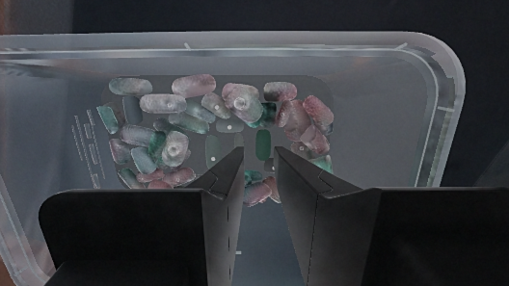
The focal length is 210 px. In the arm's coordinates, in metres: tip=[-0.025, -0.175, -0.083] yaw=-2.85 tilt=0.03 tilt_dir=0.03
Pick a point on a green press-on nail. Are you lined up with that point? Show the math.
Green press-on nail: at (265, 135)
Where the gripper would land: (257, 144)
Error right in the image ≈ 0.005 m
Error up in the image ≈ 0.006 m
Image right, in the arm's axes = (cos(yaw), sin(yaw)) = (cos(-2.85), sin(-2.85)) = (-0.958, -0.287)
Image up, in the arm's axes = (-sin(yaw), cos(yaw)) = (0.287, -0.958)
Move = error right × image right + error up × image up = 0.005 × (-0.958, -0.287) + 0.006 × (0.287, -0.958) = (-0.003, -0.007) m
New position = tip + move = (-0.025, -0.175) + (-0.003, -0.007) = (-0.028, -0.182) m
Length of the move = √((-0.003)² + (-0.007)²) = 0.008 m
Lined up (within 0.02 m)? 0.008 < 0.02, so yes
